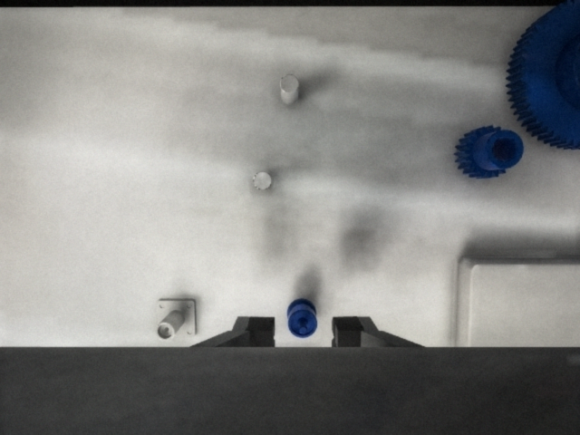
Q1. If the gripper moves 58 mm in the direction it points, is it still short of the spot at pixel x=16, y=340, or not?
1) No
2) Yes
A1. 1

Q2. quick check: the small blue gear at x=475, y=152 left or right of the tool tip
1) right
2) left
A2. 1

Q3. Give me the side offset to the spot at pixel x=253, y=41, measured from the fingertips.
1) 22 mm right
2) 22 mm left
A3. 2

